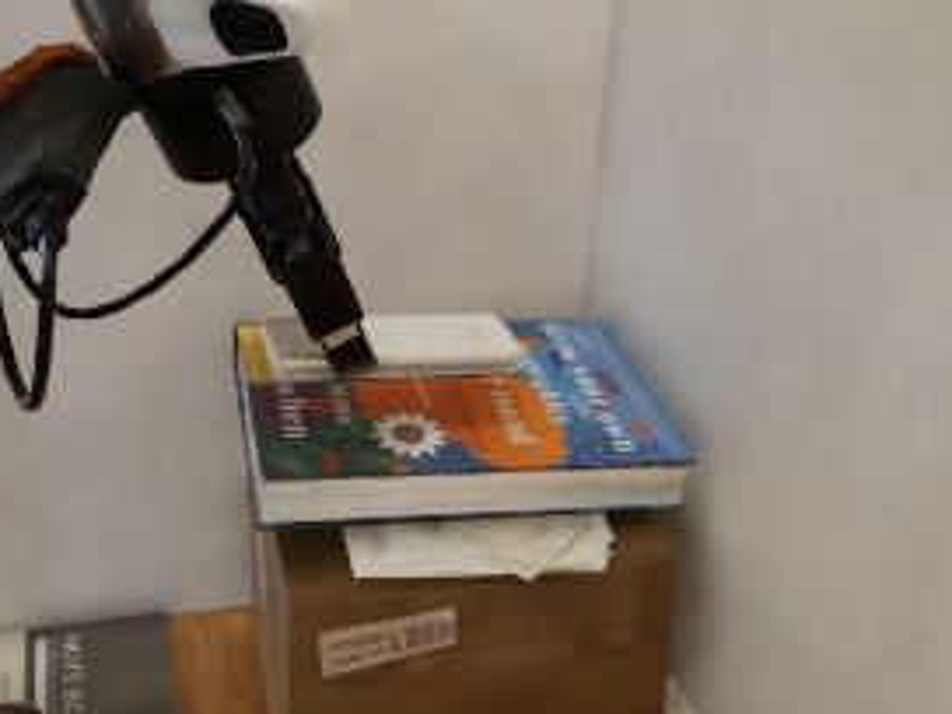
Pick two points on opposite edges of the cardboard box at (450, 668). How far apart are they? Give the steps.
Actual size ~ 22.2 cm
Opposite edges: (263, 668), (668, 668)
Apparent size = 668 - 263 = 405 px
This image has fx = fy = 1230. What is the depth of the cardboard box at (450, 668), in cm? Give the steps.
Distance = focal length * actual size / apparent size = 1230 * 22.2 / 405 = 67.4 cm
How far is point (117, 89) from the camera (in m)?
0.51
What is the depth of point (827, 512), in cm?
55.8
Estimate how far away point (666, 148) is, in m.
0.69
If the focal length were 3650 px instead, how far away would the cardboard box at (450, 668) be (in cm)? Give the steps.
Distance = focal length * actual size / apparent size = 3650 * 22.2 / 405 = 200.1 cm
